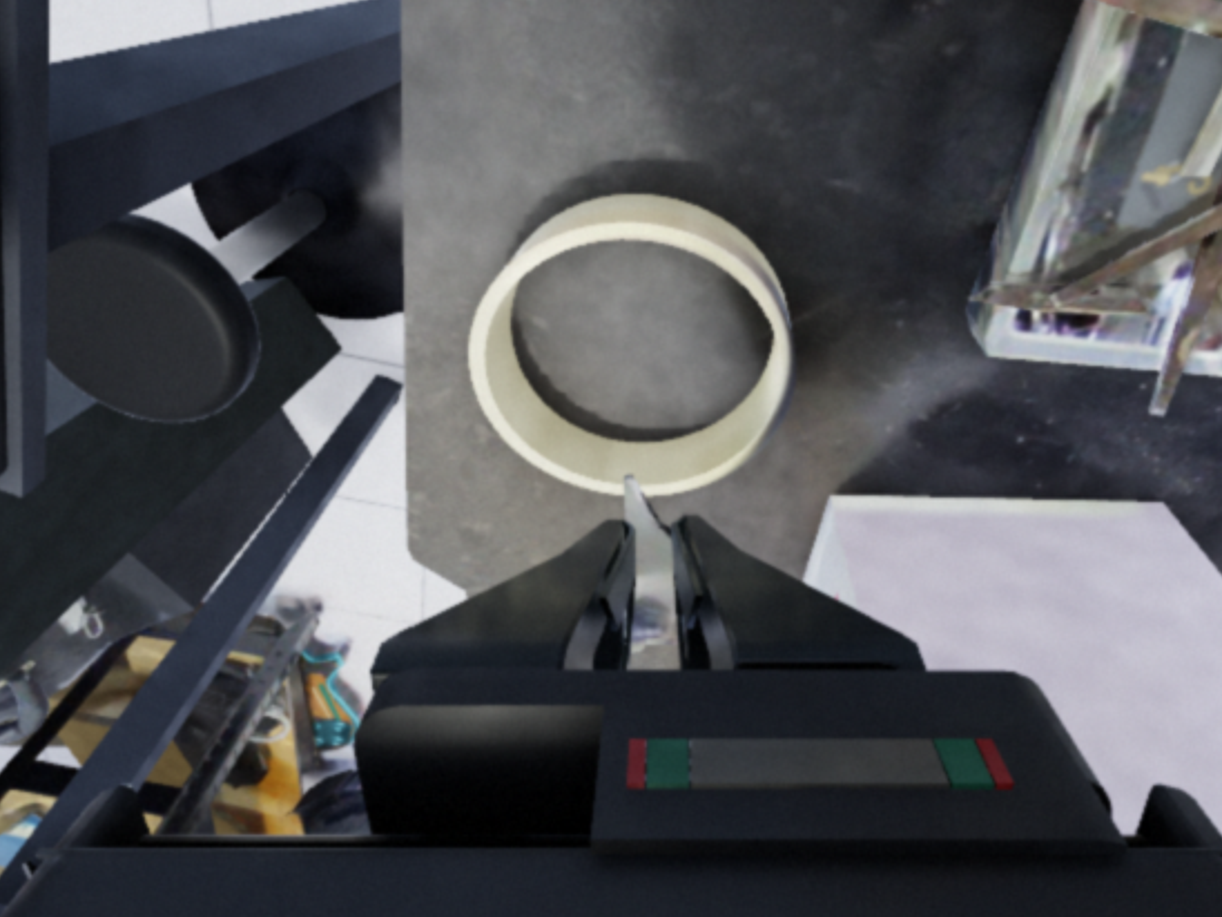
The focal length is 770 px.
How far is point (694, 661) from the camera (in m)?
0.140
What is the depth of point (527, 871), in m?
0.060
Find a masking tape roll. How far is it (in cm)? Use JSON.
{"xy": [585, 460], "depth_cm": 25.8}
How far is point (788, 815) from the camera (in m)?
0.063
